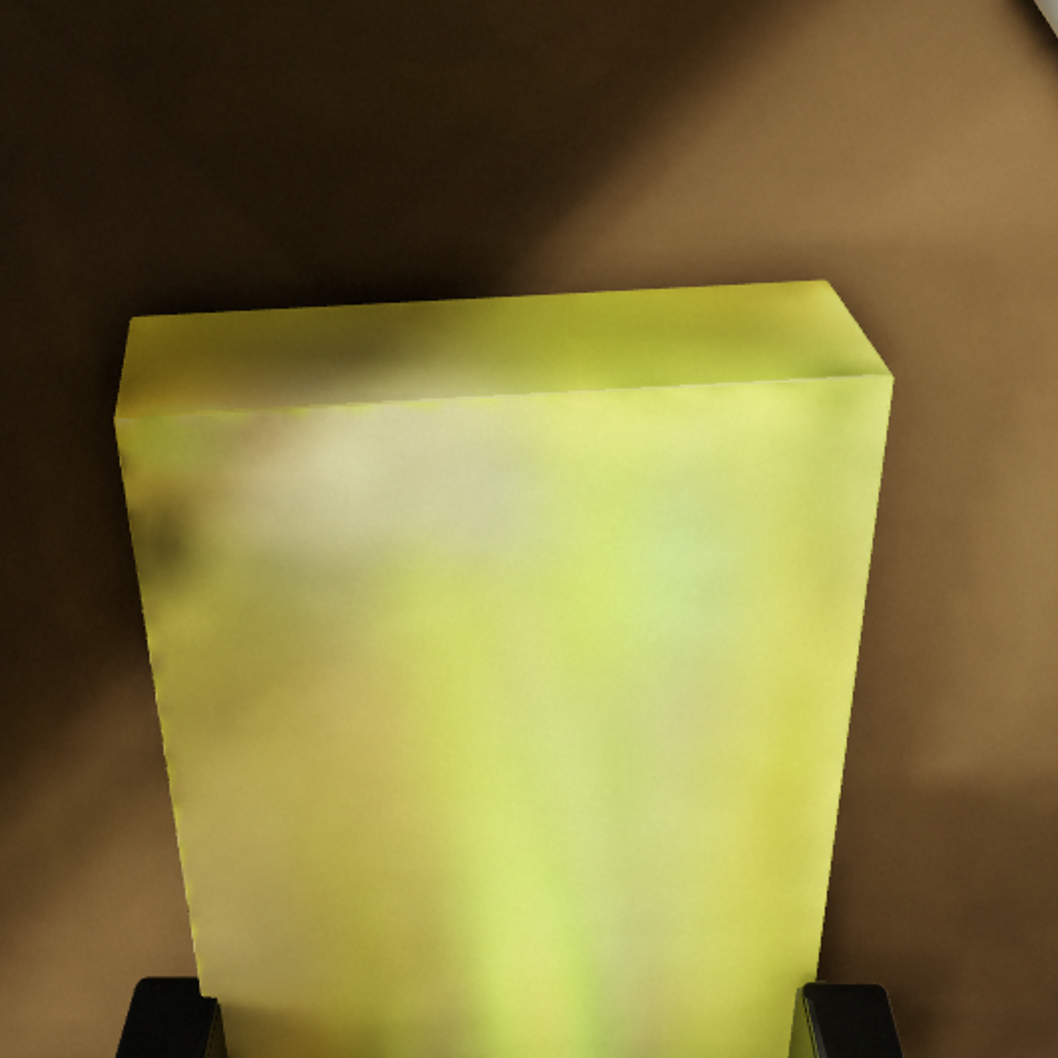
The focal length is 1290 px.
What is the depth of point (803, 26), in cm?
9.6
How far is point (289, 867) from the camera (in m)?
0.10
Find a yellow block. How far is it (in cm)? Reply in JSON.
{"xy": [421, 744], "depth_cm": 9.5}
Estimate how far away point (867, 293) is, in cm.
10.6
